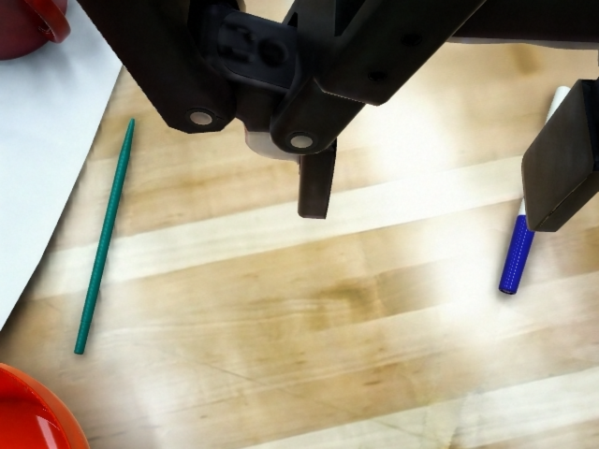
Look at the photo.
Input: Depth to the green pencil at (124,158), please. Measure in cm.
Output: 39.4 cm.
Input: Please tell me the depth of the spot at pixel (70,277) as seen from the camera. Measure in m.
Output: 0.381 m.
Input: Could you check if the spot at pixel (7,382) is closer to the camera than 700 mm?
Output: Yep.
